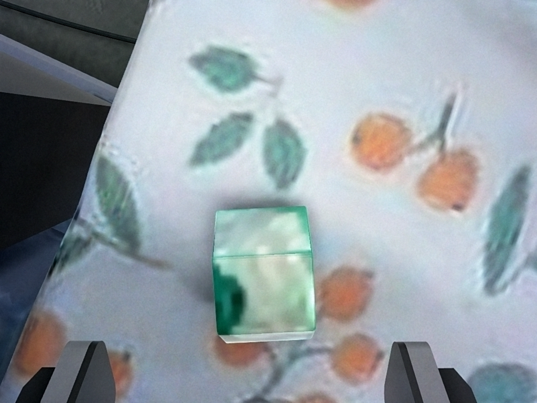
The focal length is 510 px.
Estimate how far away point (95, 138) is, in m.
0.540
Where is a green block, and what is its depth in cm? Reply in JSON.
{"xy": [291, 217], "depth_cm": 16.8}
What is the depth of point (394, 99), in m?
0.179
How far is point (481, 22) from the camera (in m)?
0.185
